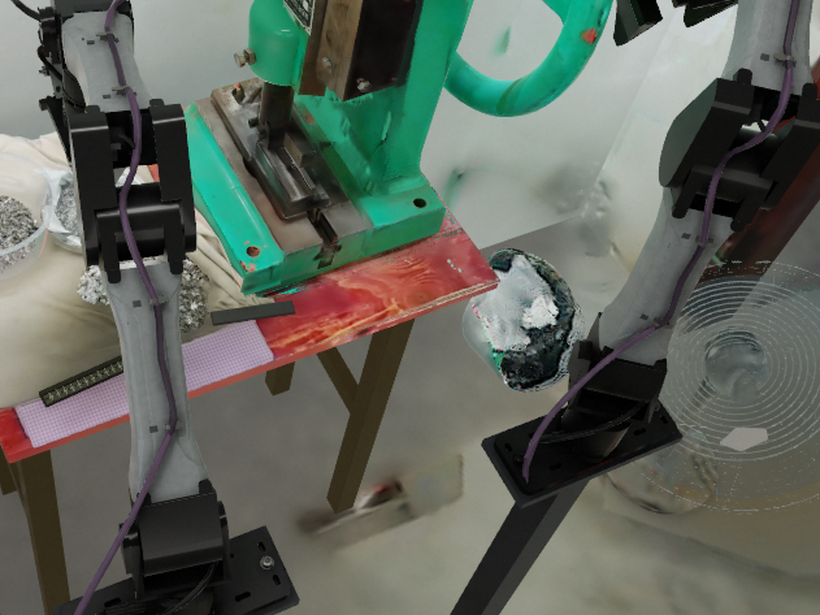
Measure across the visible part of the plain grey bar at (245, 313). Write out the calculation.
Actual span ≈ 9.3 cm
Edges: (211, 319), (293, 306)
Apparent span = √((293 − 211)² + (319 − 306)²) = 83 px
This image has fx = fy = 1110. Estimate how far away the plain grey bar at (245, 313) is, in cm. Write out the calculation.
Depth = focal length × actual span / apparent span = 1110 × 9.3 / 83 = 124.4 cm
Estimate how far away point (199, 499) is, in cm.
91.0
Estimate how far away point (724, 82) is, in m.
0.847
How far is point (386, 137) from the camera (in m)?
1.235
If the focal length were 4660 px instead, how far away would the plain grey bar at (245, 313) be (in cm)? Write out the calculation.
Depth = focal length × actual span / apparent span = 4660 × 9.3 / 83 = 522.1 cm
